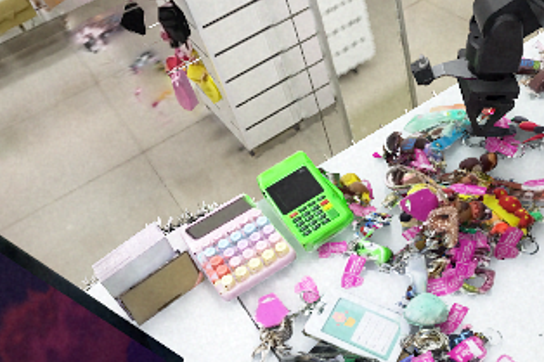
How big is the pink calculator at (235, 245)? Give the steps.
Physical size ≈ 11.1 cm
Edge pixels: (201, 268), (271, 223)
Size in pixels = √((271 − 201)² + (268 − 223)²) = 83 px
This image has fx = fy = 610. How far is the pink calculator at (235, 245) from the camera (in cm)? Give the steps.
Depth = focal length × physical size / size in pixels = 610 × 11.1 / 83 = 81.6 cm
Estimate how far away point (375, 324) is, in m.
0.725
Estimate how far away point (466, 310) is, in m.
0.729
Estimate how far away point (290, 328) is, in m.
0.758
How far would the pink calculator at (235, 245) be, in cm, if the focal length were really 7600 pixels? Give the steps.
Depth = focal length × physical size / size in pixels = 7600 × 11.1 / 83 = 1016.4 cm
